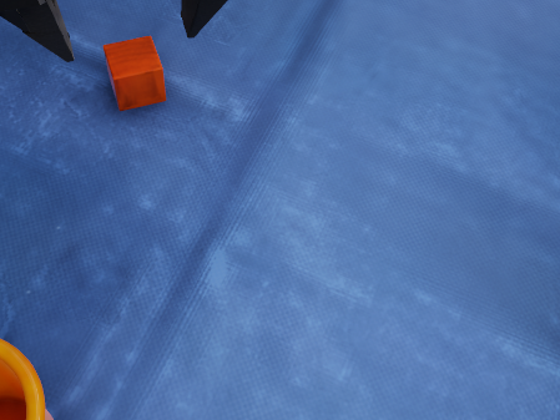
Question: depth of the orange block @ [134, 67]
(Unit: centimeters) Return JSON.
Answer: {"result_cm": 32.3}

Question: Estimate the camera's range to pixel [21, 162]. (Unit: centimeters) Return JSON.
Answer: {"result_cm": 31.9}

Question: In the actual world, pixel [511, 141] is how far from the orange block @ [134, 67], in centimeters? Return JSON.
Answer: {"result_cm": 20.0}

Question: Which of the two, pixel [511, 141] or pixel [232, 276], is further from the camera? Return JSON.
Answer: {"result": "pixel [511, 141]"}

Question: Can you see whether pixel [122, 135] or pixel [363, 332] is farther from the camera? Return JSON.
Answer: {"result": "pixel [122, 135]"}

Question: What depth would a depth sensor at the camera report for pixel [161, 138], in centimeters? Return JSON.
Answer: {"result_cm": 33.3}

Question: What's the range from the camera to pixel [303, 36], in centimeters? Return JSON.
Answer: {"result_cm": 37.9}

